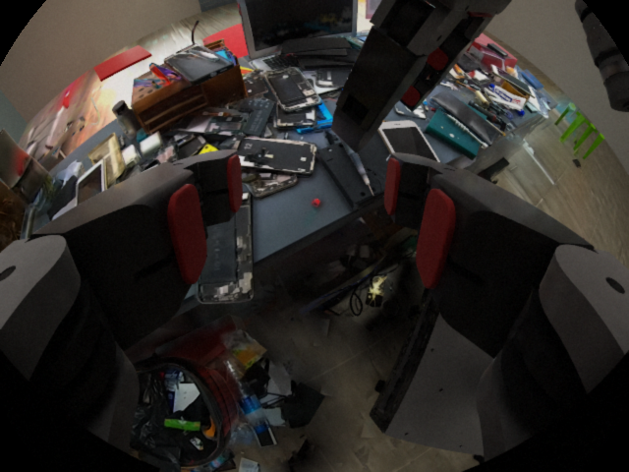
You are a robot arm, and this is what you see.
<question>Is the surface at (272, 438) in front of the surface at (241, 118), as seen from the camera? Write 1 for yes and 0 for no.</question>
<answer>0</answer>
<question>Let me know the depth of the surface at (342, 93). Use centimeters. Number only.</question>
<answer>19.1</answer>
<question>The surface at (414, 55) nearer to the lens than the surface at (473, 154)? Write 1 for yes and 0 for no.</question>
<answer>1</answer>
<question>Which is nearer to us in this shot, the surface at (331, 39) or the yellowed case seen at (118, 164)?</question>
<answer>yellowed case seen at (118, 164)</answer>
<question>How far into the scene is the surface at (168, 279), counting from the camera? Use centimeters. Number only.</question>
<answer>6.7</answer>
